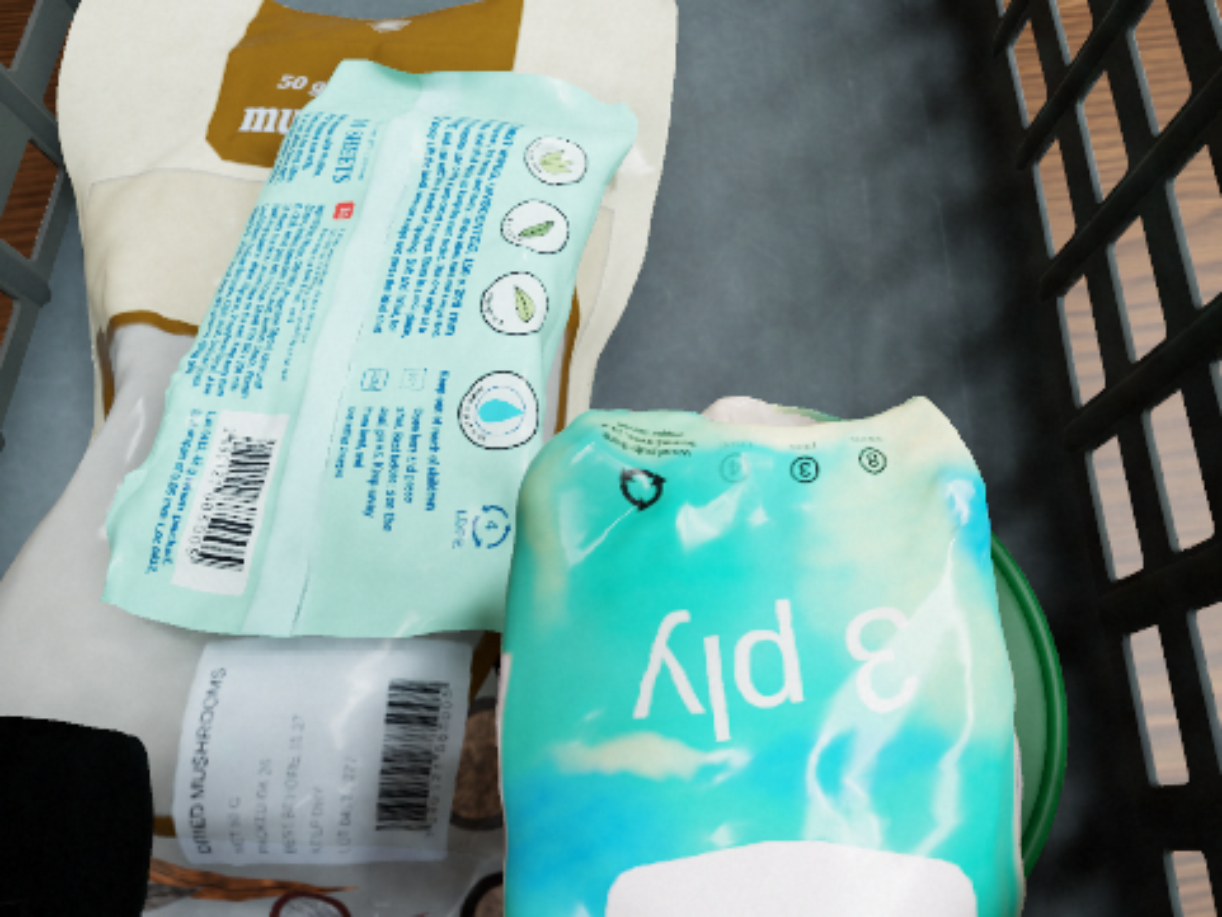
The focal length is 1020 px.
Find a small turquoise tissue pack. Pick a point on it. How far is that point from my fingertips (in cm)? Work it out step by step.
Where the fingertips would meet: pixel (734, 849), depth ≈ 7.5 cm
Small turquoise tissue pack: pixel (702, 753), depth ≈ 10.2 cm
Ahead = object depth - fingertip depth = 10.2 - 7.5 = 2.7 cm
Right of the fingertips ≈ -0.2 cm
Down from the fingertips ≈ 0.4 cm
Distance = sqrt(ahead^2 + right^2 + down^2) = sqrt(2.7^2 + (-0.2)^2 + 0.4^2) = 2.7 cm
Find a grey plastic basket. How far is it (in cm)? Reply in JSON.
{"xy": [893, 130], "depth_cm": 27.1}
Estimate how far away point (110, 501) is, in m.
0.18
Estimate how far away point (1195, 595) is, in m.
0.17
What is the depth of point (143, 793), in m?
0.07
